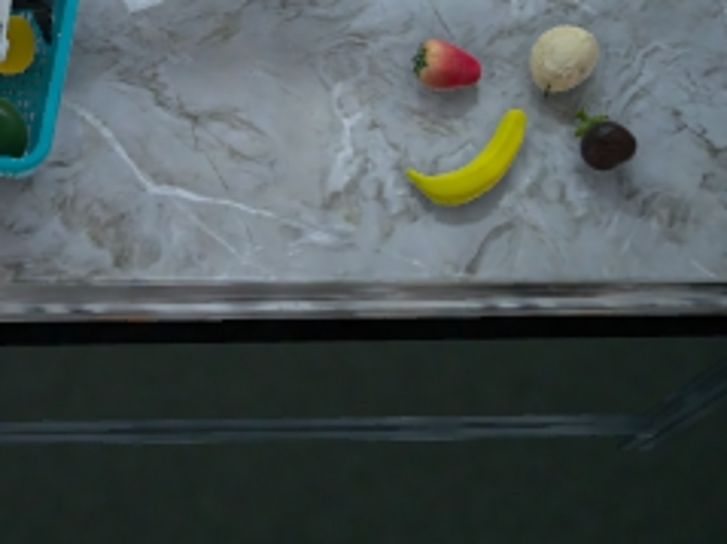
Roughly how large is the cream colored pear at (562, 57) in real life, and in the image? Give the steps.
True size ≈ 7.9 cm
Opposite edges: (532, 73), (595, 41)
Apparent size = √((595 - 532)² + (73 - 41)²) = 71 px
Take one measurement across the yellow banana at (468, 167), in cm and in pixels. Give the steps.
True size ≈ 13.5 cm
Opposite edges: (423, 194), (522, 136)
Apparent size = √((522 - 423)² + (194 - 136)²) = 115 px
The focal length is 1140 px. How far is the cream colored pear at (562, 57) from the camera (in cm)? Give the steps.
Distance from the camera = focal length · true size / apparent size = 1140 · 7.9 / 71 = 126.8 cm
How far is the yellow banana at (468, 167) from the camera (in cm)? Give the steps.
Distance from the camera = focal length · true size / apparent size = 1140 · 13.5 / 115 = 133.8 cm
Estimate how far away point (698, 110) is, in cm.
132.0
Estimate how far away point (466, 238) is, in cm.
125.6
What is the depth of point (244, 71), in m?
1.36
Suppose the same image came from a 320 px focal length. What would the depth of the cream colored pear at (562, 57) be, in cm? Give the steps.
Distance from the camera = focal length · true size / apparent size = 320 · 7.9 / 71 = 35.6 cm
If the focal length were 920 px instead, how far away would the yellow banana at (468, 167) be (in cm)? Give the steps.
Distance from the camera = focal length · true size / apparent size = 920 · 13.5 / 115 = 108.0 cm
